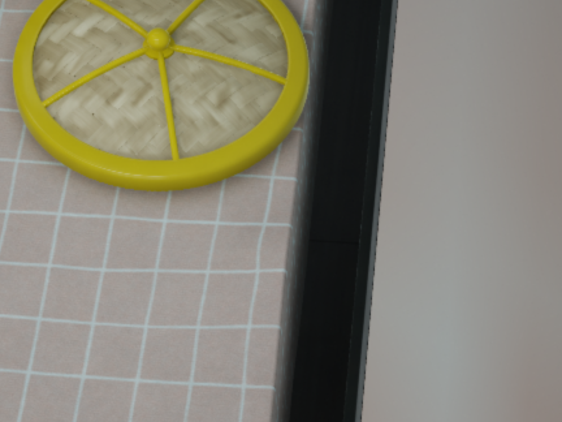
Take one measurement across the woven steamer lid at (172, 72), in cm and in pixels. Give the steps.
Actual size ≈ 22.0 cm
Endpoints: (13, 72), (309, 72)
Size in pixels = 309 − 13 = 296 px
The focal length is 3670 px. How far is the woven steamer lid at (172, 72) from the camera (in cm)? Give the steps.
Depth = focal length × actual size / size in pixels = 3670 × 22.0 / 296 = 272.8 cm
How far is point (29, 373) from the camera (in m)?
2.571
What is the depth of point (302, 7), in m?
2.766
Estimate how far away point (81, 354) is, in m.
2.578
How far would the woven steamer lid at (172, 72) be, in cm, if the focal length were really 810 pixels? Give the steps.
Depth = focal length × actual size / size in pixels = 810 × 22.0 / 296 = 60.2 cm
